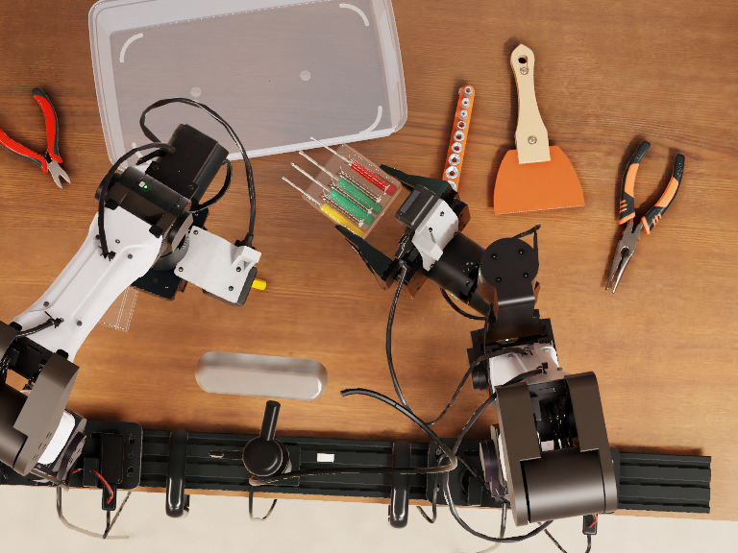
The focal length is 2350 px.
> Depth of the red handled pliers seen at 39,96 from the viewer?
About 2.52 metres from the camera.
> Is the orange scraper seen at 533,186 located more distant from the camera compared to the black cable seen at 366,392? Reply YES or NO.
YES
> Along the viewing direction, how far away is point 191,511?
It's about 3.22 metres away.
